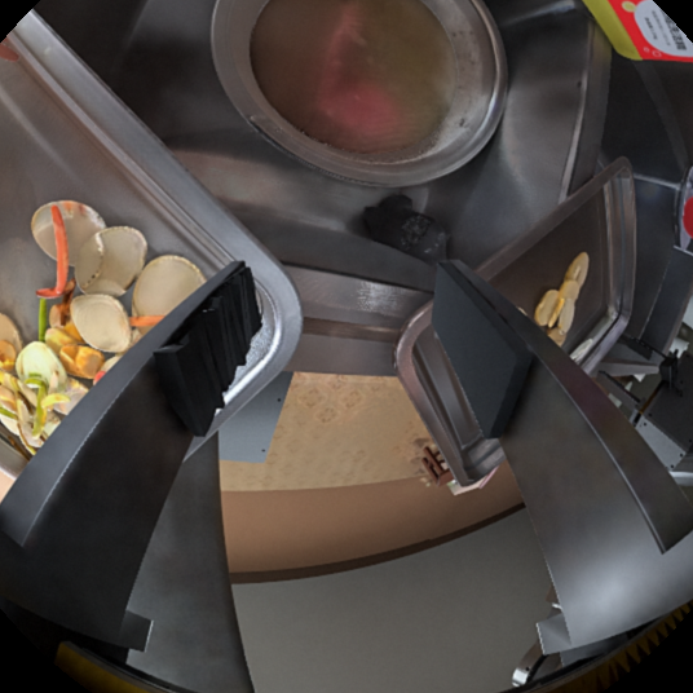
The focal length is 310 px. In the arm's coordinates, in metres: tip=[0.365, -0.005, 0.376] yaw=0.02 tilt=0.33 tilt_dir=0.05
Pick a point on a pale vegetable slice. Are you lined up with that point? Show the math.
Pale vegetable slice: at (163, 277)
Going straight down, the gripper lands at: (263, 203)
Offset right in the image: about -0.073 m
Offset up in the image: about -0.011 m
Image right, in the arm's axes = (cos(yaw), sin(yaw)) = (cos(0.02), sin(0.02)) = (1.000, 0.020)
Image up, in the arm's axes = (-sin(yaw), cos(yaw)) = (-0.020, 1.000)
Move = offset right * image right + offset up * image up = -0.073 * (1.000, 0.020) + (-0.011) * (-0.020, 1.000) = (-0.073, -0.012) m
Goal = tip + move = (0.365, -0.005) + (-0.073, -0.012) = (0.292, -0.017) m
Distance to move = sqrt((-0.073)^2 + (-0.012)^2) = 0.074 m
Lined up (within 0.02 m)? 0.074 >= 0.02, so no
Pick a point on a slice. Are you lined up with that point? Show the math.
Slice: at (551, 303)
Going straight down, the gripper lands at: (263, 203)
Offset right in the image: about 0.240 m
Offset up in the image: about -0.068 m
Image right, in the arm's axes = (cos(yaw), sin(yaw)) = (cos(0.02), sin(0.02)) = (1.000, 0.020)
Image up, in the arm's axes = (-sin(yaw), cos(yaw)) = (-0.020, 1.000)
Move = offset right * image right + offset up * image up = 0.240 * (1.000, 0.020) + (-0.068) * (-0.020, 1.000) = (0.241, -0.063) m
Goal = tip + move = (0.365, -0.005) + (0.241, -0.063) = (0.606, -0.068) m
Distance to move = sqrt(0.241^2 + (-0.063)^2) = 0.249 m
Lined up (within 0.02 m)? 0.249 >= 0.02, so no
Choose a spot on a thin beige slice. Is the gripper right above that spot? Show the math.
Thin beige slice: at (124, 261)
Going straight down, the gripper lands at: (263, 203)
Offset right in the image: about -0.093 m
Offset up in the image: about 0.003 m
Image right, in the arm's axes = (cos(yaw), sin(yaw)) = (cos(0.02), sin(0.02)) = (1.000, 0.020)
Image up, in the arm's axes = (-sin(yaw), cos(yaw)) = (-0.020, 1.000)
Move = offset right * image right + offset up * image up = -0.093 * (1.000, 0.020) + 0.003 * (-0.020, 1.000) = (-0.093, 0.001) m
Goal = tip + move = (0.365, -0.005) + (-0.093, 0.001) = (0.272, -0.004) m
Distance to move = sqrt((-0.093)^2 + 0.001^2) = 0.093 m
Lined up (within 0.02 m)? 0.093 >= 0.02, so no
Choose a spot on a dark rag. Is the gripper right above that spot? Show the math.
Dark rag: at (384, 229)
Going straight down, the gripper lands at: (263, 203)
Offset right in the image: about 0.166 m
Offset up in the image: about -0.044 m
Image right, in the arm's axes = (cos(yaw), sin(yaw)) = (cos(0.02), sin(0.02)) = (1.000, 0.020)
Image up, in the arm's axes = (-sin(yaw), cos(yaw)) = (-0.020, 1.000)
Move = offset right * image right + offset up * image up = 0.166 * (1.000, 0.020) + (-0.044) * (-0.020, 1.000) = (0.167, -0.041) m
Goal = tip + move = (0.365, -0.005) + (0.167, -0.041) = (0.532, -0.046) m
Distance to move = sqrt(0.167^2 + (-0.041)^2) = 0.172 m
Lined up (within 0.02 m)? 0.172 >= 0.02, so no
